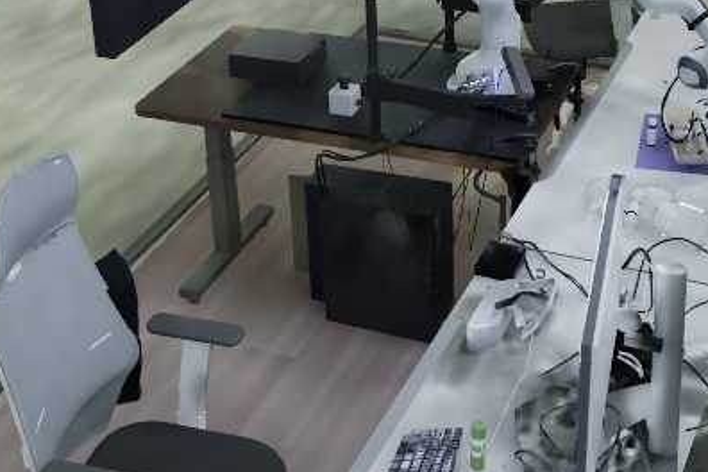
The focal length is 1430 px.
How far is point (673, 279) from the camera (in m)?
2.614
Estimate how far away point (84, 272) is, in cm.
328.1
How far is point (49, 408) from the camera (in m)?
3.121
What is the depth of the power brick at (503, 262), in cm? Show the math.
Physical size ≈ 10.5 cm
Opposite edges: (479, 256), (521, 267)
Apparent size = √((521 - 479)² + (267 - 256)²) = 43 px
Distance = focal length · physical size / apparent size = 1430 · 10.5 / 43 = 349.2 cm
